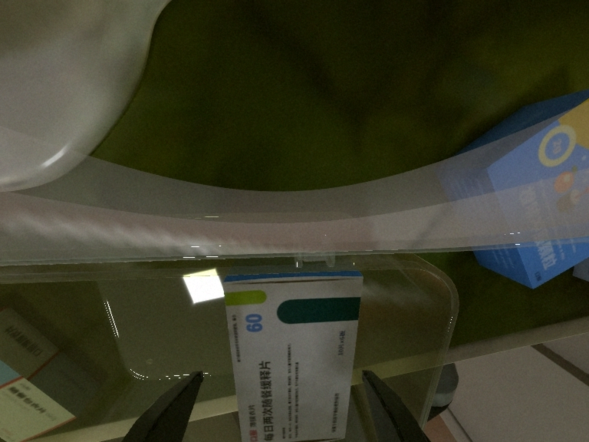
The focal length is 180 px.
how much sideways and how much vertical for the gripper to target the spot at pixel (542, 84)
No need to be exact. Say it as you would aloud.
Nineteen centimetres to the right / seventeen centimetres up.

Looking down the gripper's axis, how far ahead of the tips is the spot at pixel (242, 4)? No need to be exact. Say it as you would aloud.
Five centimetres.

The spot at pixel (242, 4): left or right of the hand?
Left.

How far must I translate sideways so my jaws align with the spot at pixel (1, 41)? No need to be exact. Say it as you would aloud.
Fifteen centimetres to the left.

